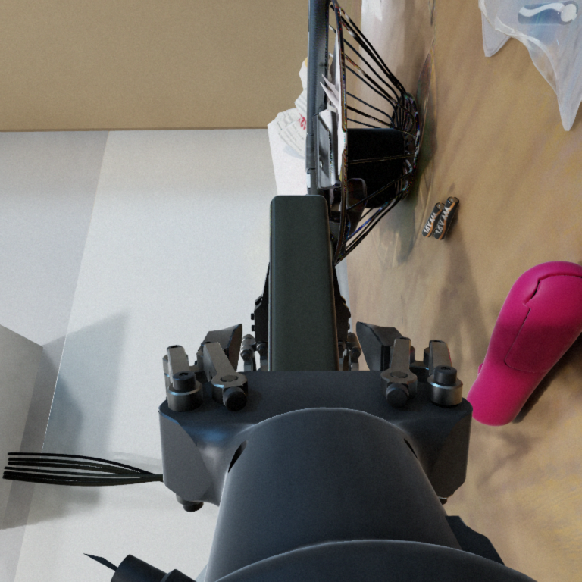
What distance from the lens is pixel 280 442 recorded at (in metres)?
0.083

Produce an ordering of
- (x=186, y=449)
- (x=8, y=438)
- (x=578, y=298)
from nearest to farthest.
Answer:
(x=186, y=449), (x=578, y=298), (x=8, y=438)

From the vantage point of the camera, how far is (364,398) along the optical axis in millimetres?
124

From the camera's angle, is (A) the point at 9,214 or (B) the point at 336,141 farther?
(A) the point at 9,214

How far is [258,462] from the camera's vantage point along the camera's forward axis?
0.267 feet

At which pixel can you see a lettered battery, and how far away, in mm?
[443,227], 370 mm

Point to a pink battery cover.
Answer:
(551, 296)

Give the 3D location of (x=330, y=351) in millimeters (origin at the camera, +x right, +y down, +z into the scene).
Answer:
(25, 38, 256)

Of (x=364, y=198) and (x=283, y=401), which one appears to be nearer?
(x=283, y=401)

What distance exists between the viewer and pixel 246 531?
0.065 m

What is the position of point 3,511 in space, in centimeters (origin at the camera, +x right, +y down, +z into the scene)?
(-61.3, 47.1, 86.5)

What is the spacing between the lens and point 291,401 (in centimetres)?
12.2

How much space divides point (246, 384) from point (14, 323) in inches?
45.69

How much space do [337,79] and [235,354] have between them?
326 millimetres

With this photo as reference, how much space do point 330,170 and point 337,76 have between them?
94mm

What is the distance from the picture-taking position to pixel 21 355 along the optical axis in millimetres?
936

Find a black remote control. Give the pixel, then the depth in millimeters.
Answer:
(301, 317), 266 millimeters

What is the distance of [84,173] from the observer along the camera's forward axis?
1251mm

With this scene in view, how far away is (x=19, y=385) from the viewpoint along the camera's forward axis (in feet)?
3.037

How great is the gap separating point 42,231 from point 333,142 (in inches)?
42.18

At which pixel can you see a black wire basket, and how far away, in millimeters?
(344, 108), 353 millimeters
